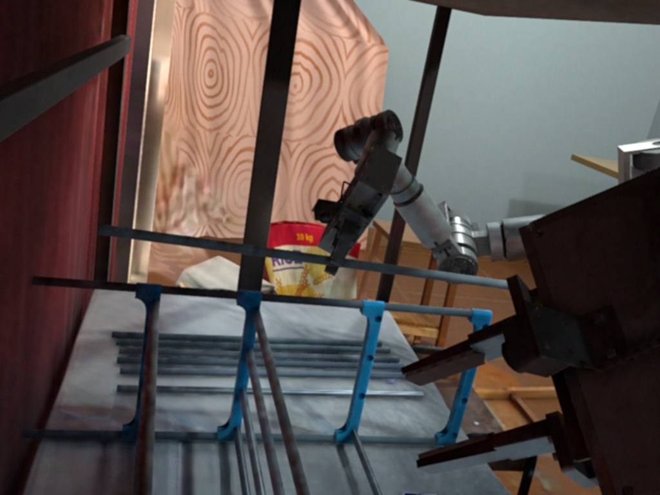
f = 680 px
Which has the lower depth value, point (200, 309) or point (318, 459)?
That would be point (318, 459).
Distance of the grey metal rod near (163, 388) from the lens in centimetres?
116.3 centimeters or so.
distance camera point (350, 140)
Measure in centimetres.
108.2 centimeters.
Point (69, 121) and point (590, 334): which one is nearer to the camera?
Should be point (590, 334).
How far is it from point (404, 318) over to the grey metal rod near (163, 388) in centimetres?
Looks like 135.3 centimeters.
Give me the range from the camera to point (55, 352). Measure in centimetres.
Estimated at 121.6 centimeters.
Please tell me the depth of point (404, 318) as seen from the camera. Measure in centimetres.
It's roughly 239.9 centimeters from the lens.
